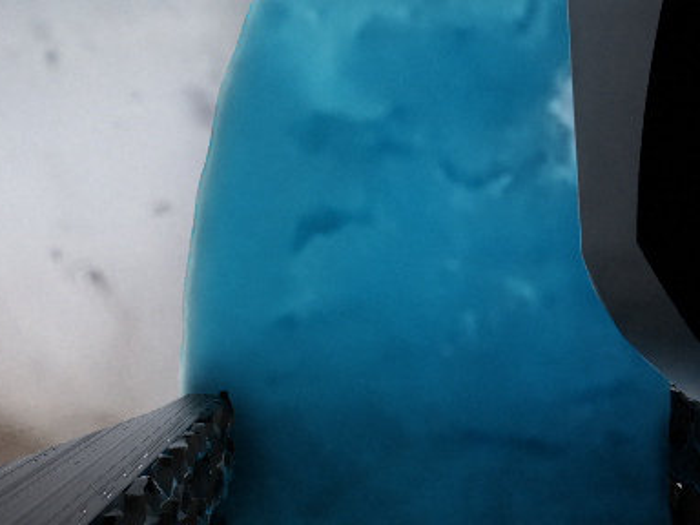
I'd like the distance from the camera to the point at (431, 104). Approx. 8 cm
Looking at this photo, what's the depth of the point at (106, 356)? Approx. 13 cm
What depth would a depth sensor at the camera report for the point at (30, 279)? Approx. 12 cm
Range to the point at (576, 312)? Approx. 8 cm
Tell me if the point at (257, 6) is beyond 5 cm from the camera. Yep
